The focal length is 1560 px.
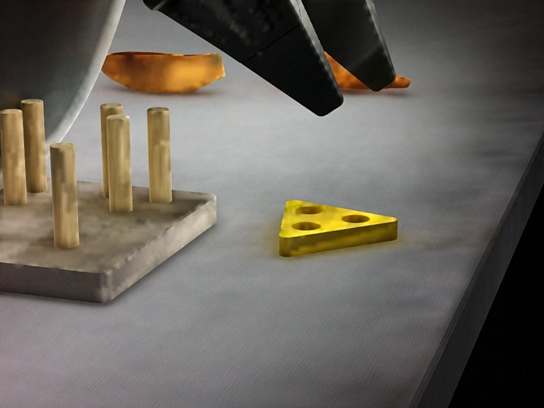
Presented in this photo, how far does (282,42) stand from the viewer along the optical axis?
572 mm

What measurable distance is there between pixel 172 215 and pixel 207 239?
2.0 centimetres

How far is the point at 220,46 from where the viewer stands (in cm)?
57.6

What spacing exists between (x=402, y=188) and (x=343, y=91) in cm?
21.2

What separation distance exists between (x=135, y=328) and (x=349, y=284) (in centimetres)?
8.6

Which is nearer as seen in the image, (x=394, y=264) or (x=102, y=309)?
(x=102, y=309)

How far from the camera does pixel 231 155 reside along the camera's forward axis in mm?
755

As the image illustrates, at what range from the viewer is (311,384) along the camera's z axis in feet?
1.575

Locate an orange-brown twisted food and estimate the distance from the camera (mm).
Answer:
(137, 68), 896 mm

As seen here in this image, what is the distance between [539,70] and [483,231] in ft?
1.118

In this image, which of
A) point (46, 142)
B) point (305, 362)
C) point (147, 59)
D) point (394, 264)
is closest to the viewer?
point (305, 362)

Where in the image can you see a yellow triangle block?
[312, 231]

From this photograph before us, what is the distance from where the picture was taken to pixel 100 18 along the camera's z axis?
0.713 metres

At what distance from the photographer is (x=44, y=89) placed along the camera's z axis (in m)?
0.665

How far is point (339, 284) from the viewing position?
0.570 m

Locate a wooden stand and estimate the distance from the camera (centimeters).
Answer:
[71, 224], 57.3 centimeters

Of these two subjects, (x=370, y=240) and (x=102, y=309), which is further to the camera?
(x=370, y=240)

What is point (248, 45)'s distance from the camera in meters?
0.575

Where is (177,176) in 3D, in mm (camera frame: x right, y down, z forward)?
(-44, -13, 718)

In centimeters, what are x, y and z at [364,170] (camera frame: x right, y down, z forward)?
(4.3, -1.6, 72.7)
